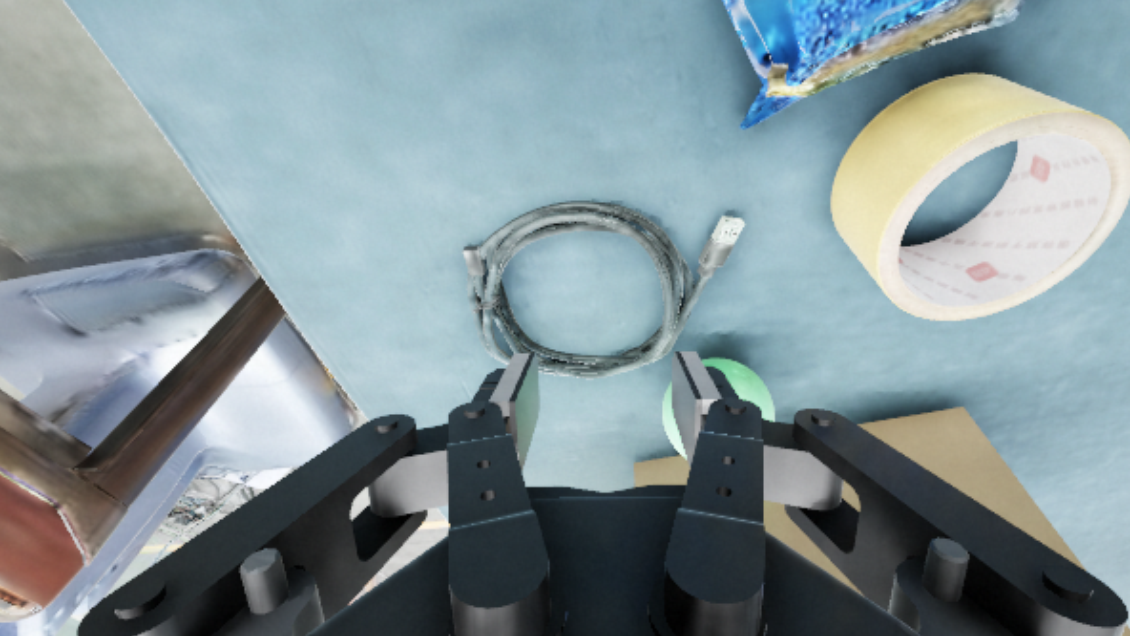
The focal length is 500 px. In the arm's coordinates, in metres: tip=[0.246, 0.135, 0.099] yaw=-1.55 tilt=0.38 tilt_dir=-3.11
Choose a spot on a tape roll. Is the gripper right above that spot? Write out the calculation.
Tape roll: at (989, 262)
Going straight down, the gripper lands at: (602, 227)
Offset right in the picture ≈ 0.179 m
Offset up in the picture ≈ -0.010 m
Picture right, in the arm's axes = (cos(yaw), sin(yaw)) = (cos(-1.55), sin(-1.55)) = (0.021, -1.000)
Picture up, in the arm's axes = (-sin(yaw), cos(yaw)) = (1.000, 0.021)
Move = offset right × picture right + offset up × picture up = 0.179 × (0.021, -1.000) + (-0.010) × (1.000, 0.021) = (-0.006, -0.179) m
New position = tip + move = (0.246, 0.135) + (-0.006, -0.179) = (0.240, -0.044) m
Distance to move = √((-0.006)² + (-0.179)²) = 0.179 m
Lined up (within 0.02 m)? 0.179 ≥ 0.02, so no
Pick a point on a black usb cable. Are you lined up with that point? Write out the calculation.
Black usb cable: at (670, 277)
Going straight down, the gripper lands at: (602, 227)
Offset right in the picture ≈ 0.034 m
Offset up in the picture ≈ -0.028 m
Picture right, in the arm's axes = (cos(yaw), sin(yaw)) = (cos(-1.55), sin(-1.55)) = (0.021, -1.000)
Picture up, in the arm's axes = (-sin(yaw), cos(yaw)) = (1.000, 0.021)
Move = offset right × picture right + offset up × picture up = 0.034 × (0.021, -1.000) + (-0.028) × (1.000, 0.021) = (-0.027, -0.035) m
New position = tip + move = (0.246, 0.135) + (-0.027, -0.035) = (0.219, 0.100) m
Distance to move = √((-0.027)² + (-0.035)²) = 0.044 m
Lined up (within 0.02 m)? 0.044 ≥ 0.02, so no
